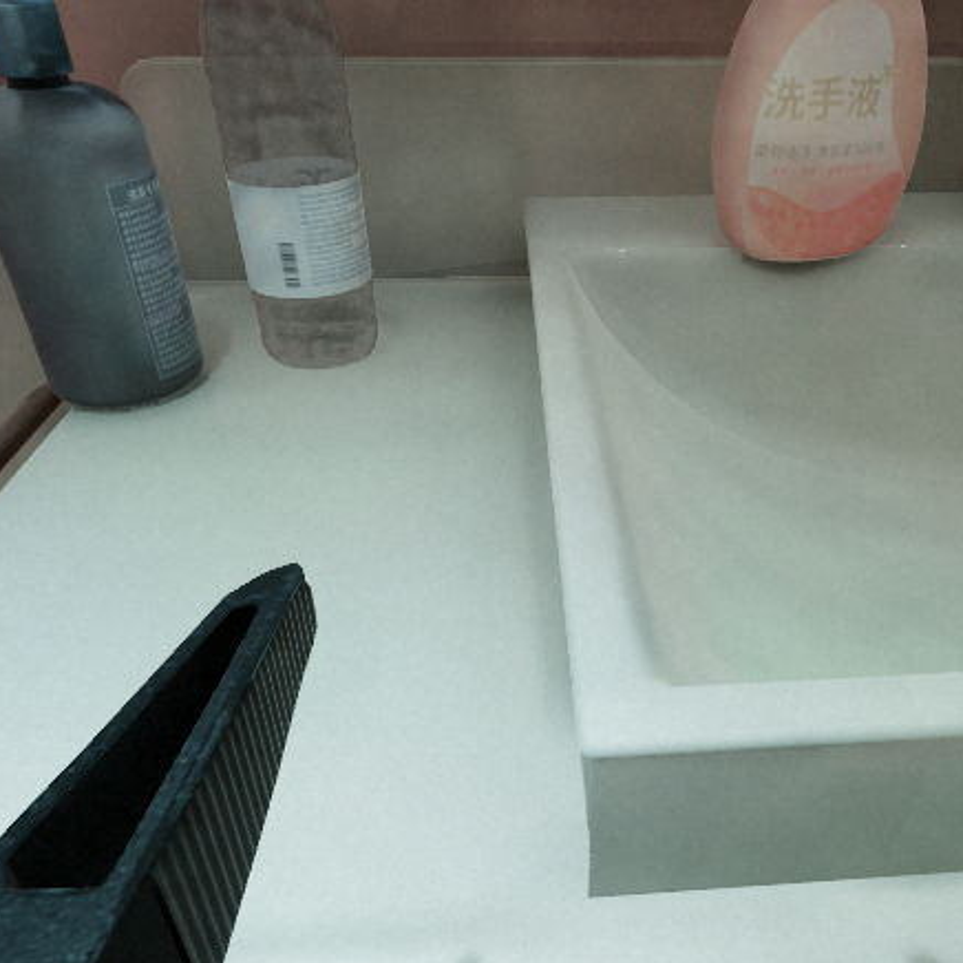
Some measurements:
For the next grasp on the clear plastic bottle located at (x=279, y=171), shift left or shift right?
For the clear plastic bottle located at (x=279, y=171), it's left.

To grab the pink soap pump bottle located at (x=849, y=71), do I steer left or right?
I'd say right.

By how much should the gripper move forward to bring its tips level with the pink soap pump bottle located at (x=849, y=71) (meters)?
Roughly 0.353 m.

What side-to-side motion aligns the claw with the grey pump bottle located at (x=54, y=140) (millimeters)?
My estimate is 224 mm left.

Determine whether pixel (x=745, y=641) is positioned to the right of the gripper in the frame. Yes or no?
yes

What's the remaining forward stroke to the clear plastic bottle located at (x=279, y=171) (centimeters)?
33.6 cm.

